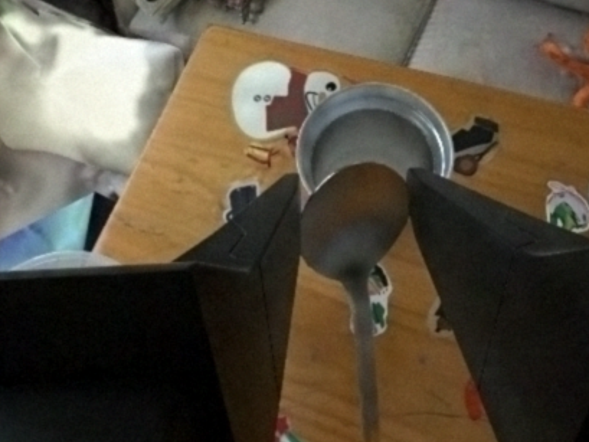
- measured depth of the spoon located at (339, 222): 11 cm
- the spot at pixel (196, 174) camera distance: 37 cm
- straight-line distance the spoon located at (339, 222) to the spot at pixel (114, 278): 8 cm
- the spot at pixel (114, 278) vs the spot at pixel (278, 333) nearer: the spot at pixel (114, 278)
- distance from camera to the spot at pixel (353, 205): 11 cm
- the spot at pixel (542, 163) distance from lens: 33 cm
